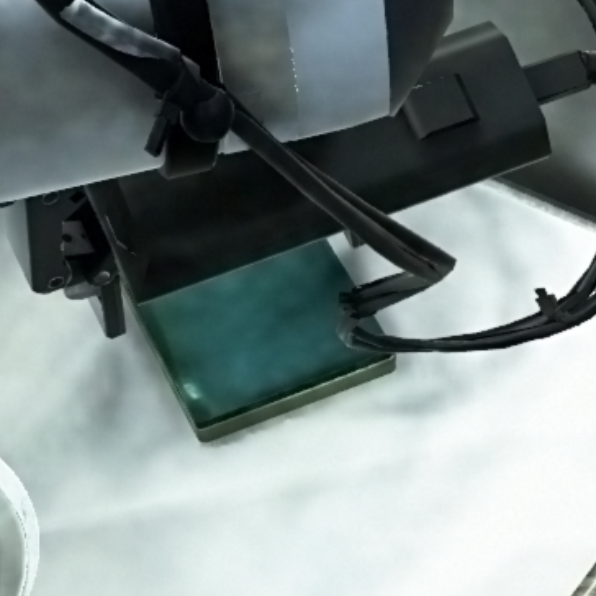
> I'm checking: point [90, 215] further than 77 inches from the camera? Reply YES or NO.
NO
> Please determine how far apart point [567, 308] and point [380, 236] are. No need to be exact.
6 inches
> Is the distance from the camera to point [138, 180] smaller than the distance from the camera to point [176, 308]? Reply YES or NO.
YES
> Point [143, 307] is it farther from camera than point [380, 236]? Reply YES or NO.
YES
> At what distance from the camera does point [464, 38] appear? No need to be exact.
36 inches
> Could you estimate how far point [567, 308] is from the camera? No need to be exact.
37 inches
